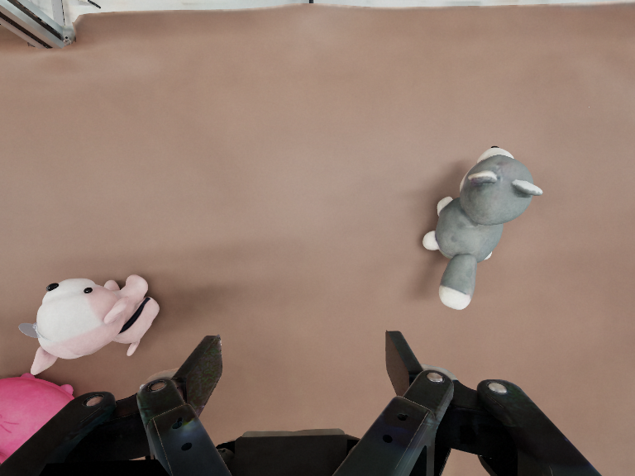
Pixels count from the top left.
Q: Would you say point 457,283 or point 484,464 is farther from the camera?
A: point 457,283
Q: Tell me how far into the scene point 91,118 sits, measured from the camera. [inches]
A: About 20.8 inches.
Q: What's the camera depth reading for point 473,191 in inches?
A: Somewhere near 17.6 inches.
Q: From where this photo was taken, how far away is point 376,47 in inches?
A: About 21.5 inches.
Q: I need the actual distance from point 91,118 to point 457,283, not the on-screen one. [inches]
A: They're about 28.3 inches apart.
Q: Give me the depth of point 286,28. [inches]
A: Roughly 20.6 inches from the viewpoint.
